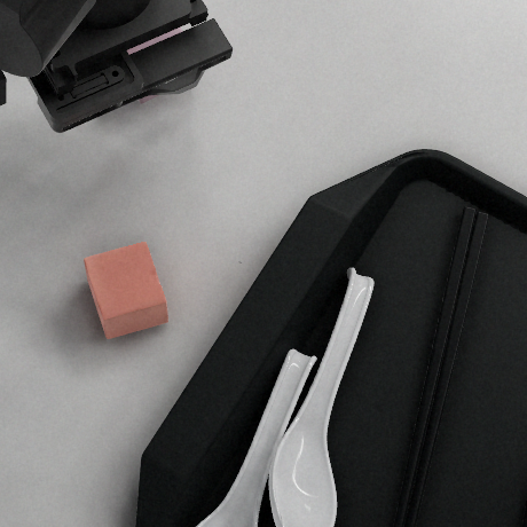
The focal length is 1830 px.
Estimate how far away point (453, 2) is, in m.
1.047
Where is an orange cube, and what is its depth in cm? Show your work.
Position in the image: (116, 285)
Opposite edges: (114, 249), (139, 330)
Size in pixels = √((139 − 114)² + (330 − 249)²) = 85 px
True size ≈ 4.7 cm
Distance = focal length × true size ÷ size in pixels = 1830 × 4.7 ÷ 85 = 101.2 cm
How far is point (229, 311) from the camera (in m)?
0.972
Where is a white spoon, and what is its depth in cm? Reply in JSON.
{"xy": [307, 493], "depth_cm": 92.5}
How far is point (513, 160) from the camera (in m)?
1.007
